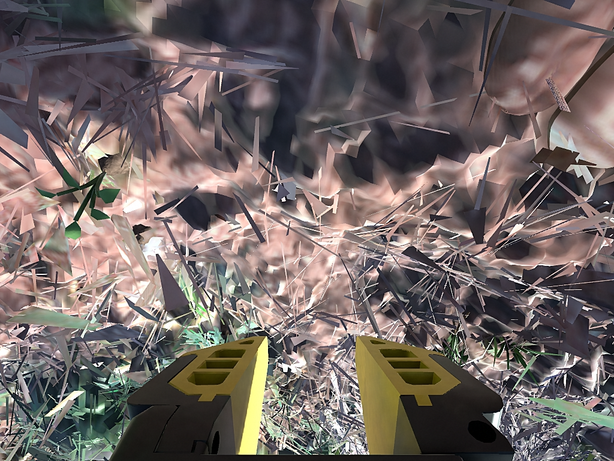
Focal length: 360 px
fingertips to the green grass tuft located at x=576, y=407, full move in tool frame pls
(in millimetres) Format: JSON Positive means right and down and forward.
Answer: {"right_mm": 142, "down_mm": 54, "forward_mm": 21}
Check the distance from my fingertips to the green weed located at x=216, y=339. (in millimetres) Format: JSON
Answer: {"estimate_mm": 119}
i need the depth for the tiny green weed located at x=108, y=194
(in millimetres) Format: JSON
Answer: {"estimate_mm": 141}
